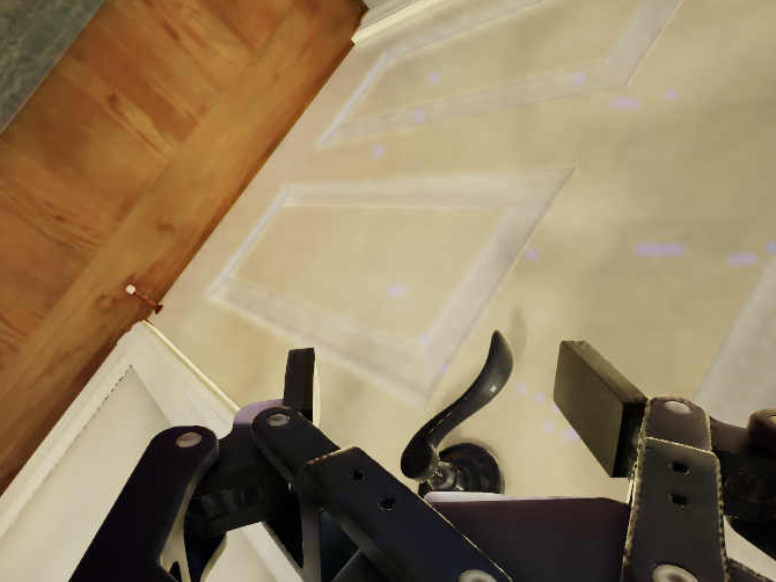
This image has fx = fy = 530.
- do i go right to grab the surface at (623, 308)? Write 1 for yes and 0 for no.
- 1
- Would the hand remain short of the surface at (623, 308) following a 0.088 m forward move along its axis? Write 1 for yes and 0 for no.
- 1
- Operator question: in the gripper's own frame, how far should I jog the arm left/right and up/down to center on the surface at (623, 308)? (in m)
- right: 0.167 m, down: 0.049 m
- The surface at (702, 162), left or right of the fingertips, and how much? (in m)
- right: 0.237 m
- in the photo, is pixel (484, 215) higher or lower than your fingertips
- higher
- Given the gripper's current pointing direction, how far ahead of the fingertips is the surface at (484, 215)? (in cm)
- about 37.3 cm
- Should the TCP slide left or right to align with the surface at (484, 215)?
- right
